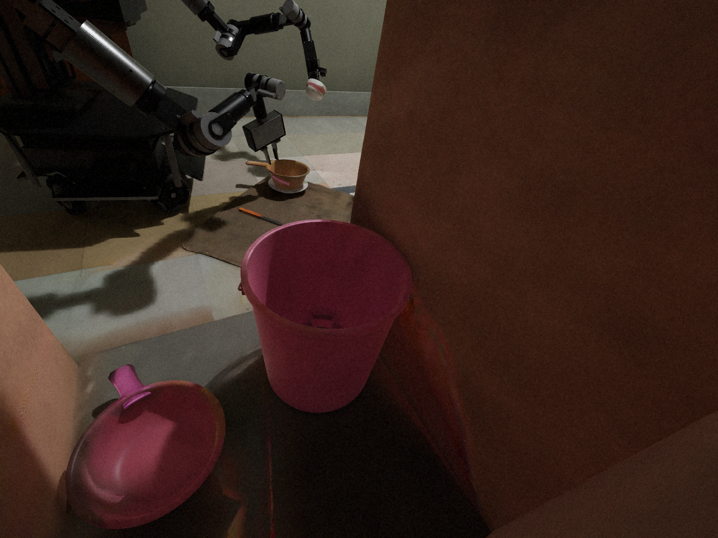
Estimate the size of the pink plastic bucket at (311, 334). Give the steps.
True span: about 38.1 cm
Opposite edges: (270, 385), (353, 224)
Span in the image = sqrt((353 - 270)^2 + (385 - 224)^2) = 181 px
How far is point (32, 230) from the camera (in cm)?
101.8
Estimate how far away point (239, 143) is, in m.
1.74
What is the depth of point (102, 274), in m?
0.93
